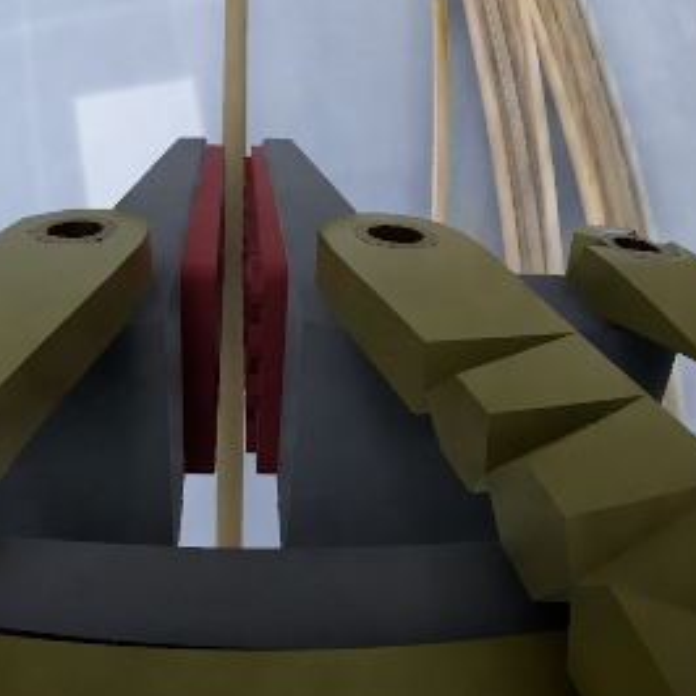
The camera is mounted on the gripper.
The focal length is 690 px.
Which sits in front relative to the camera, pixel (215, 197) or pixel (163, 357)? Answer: Pixel (163, 357).
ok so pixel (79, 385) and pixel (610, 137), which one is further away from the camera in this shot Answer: Pixel (610, 137).
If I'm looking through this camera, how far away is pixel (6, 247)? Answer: Approximately 39 mm.
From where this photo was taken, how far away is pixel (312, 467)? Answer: Approximately 49 mm.
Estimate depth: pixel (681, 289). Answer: Approximately 45 mm.
